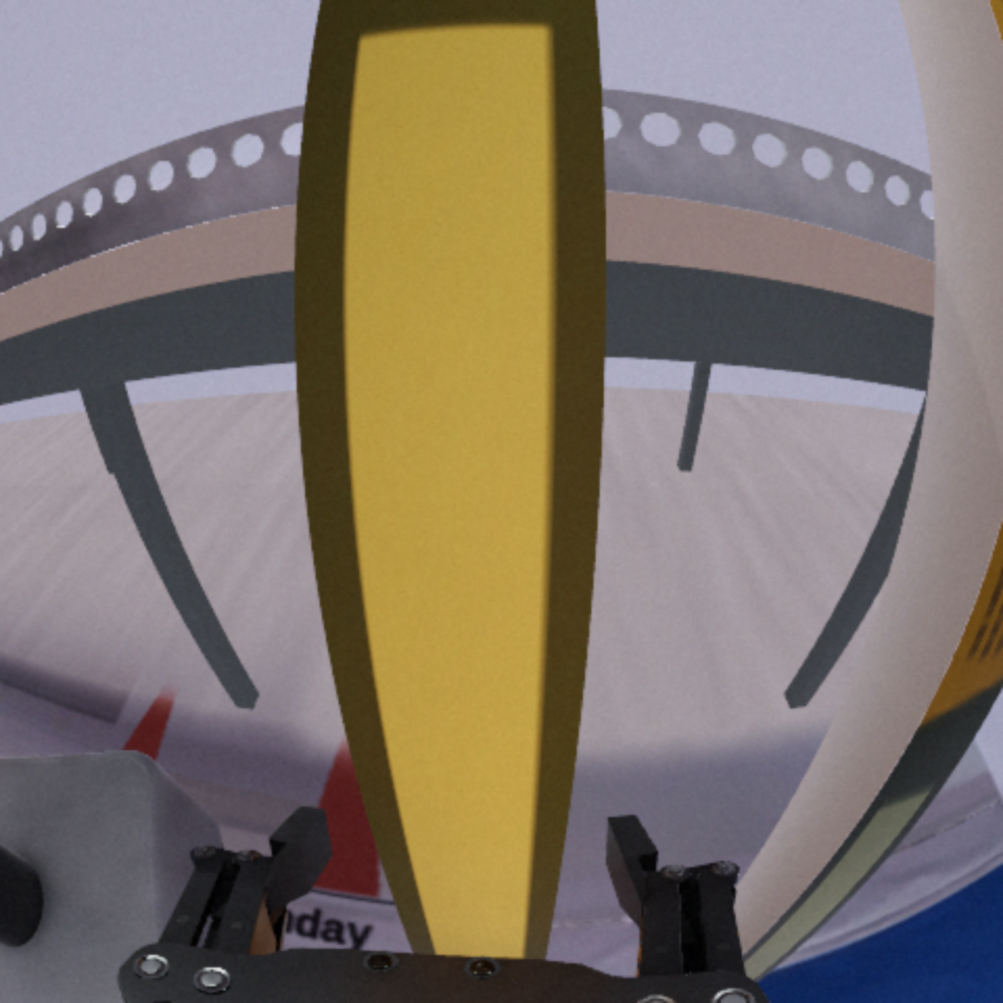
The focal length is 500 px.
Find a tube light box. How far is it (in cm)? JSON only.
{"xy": [471, 247], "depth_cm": 6.9}
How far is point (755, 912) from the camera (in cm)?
18.1
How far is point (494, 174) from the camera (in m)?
0.066
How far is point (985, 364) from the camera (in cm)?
9.1
